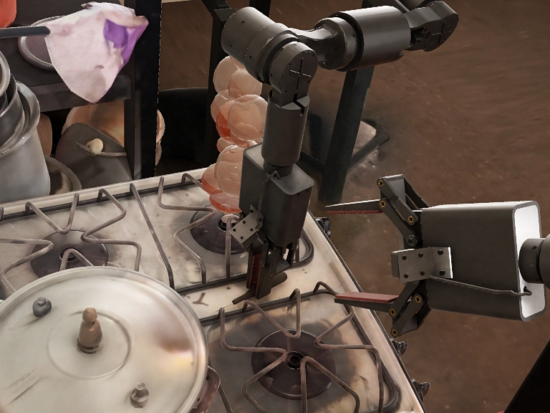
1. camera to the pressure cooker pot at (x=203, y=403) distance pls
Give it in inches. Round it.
Roughly 32 inches.
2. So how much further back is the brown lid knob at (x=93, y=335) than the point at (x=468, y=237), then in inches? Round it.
Roughly 5 inches.
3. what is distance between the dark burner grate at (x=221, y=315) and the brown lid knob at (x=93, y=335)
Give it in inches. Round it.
Roughly 10 inches.
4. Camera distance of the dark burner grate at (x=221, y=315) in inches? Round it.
Roughly 40 inches.
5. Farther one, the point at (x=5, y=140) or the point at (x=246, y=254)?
The point at (x=5, y=140).
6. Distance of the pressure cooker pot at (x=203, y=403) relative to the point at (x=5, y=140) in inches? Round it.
Roughly 29 inches.
